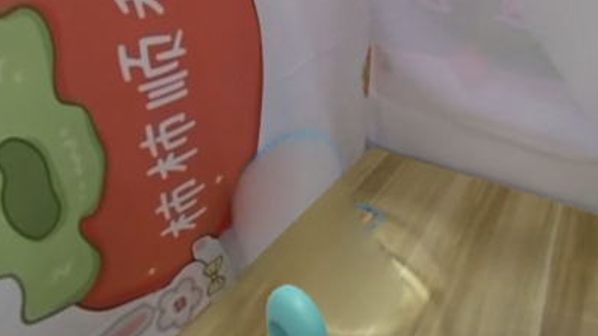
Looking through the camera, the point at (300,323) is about 9.7 cm away.
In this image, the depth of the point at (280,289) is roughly 10.4 cm.
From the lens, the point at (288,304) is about 9.9 cm away.
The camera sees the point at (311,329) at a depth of 9.7 cm.
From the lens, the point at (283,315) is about 10.0 cm away.
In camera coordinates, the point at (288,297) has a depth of 10.0 cm.
